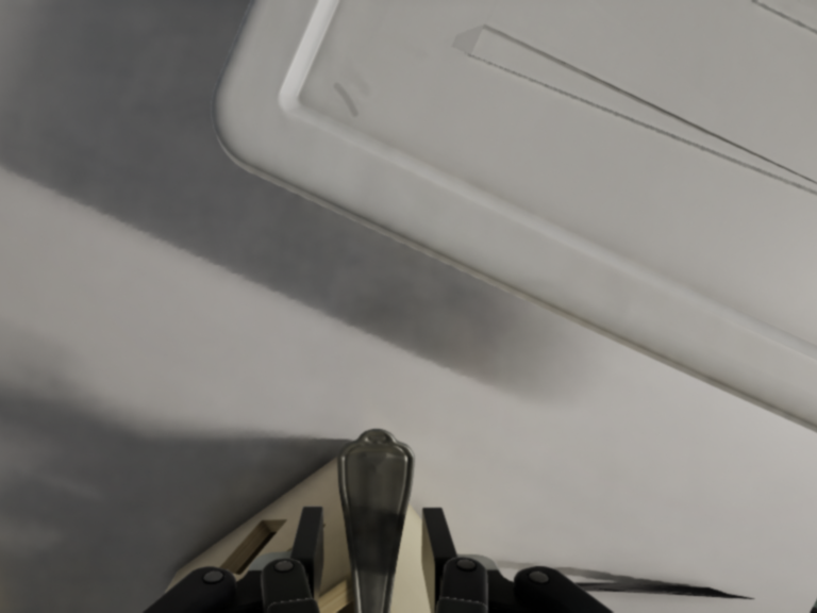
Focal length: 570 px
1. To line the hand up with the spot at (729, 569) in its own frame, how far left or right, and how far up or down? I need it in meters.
0.219 right / 0.092 down
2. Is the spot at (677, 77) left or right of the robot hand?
right
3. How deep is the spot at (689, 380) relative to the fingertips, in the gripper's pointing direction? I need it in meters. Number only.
0.133
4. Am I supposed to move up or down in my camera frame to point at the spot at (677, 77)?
up
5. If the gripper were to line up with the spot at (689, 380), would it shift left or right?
right
